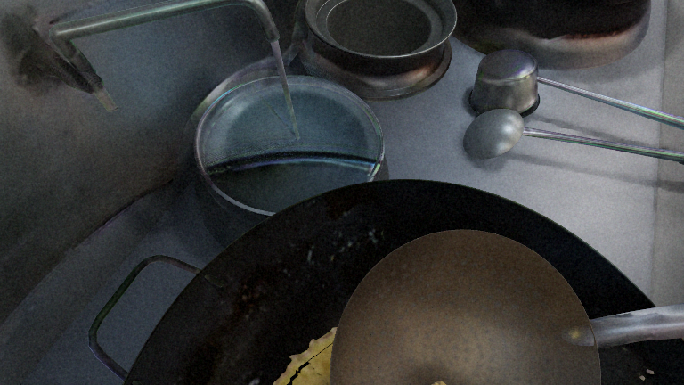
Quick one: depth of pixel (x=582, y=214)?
About 33 inches from the camera.
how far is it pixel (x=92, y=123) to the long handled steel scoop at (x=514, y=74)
It's about 30 inches.
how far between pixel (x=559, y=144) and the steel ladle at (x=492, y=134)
approx 7 inches
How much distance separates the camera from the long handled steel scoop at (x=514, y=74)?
Looks like 35 inches.
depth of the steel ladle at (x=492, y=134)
About 34 inches.
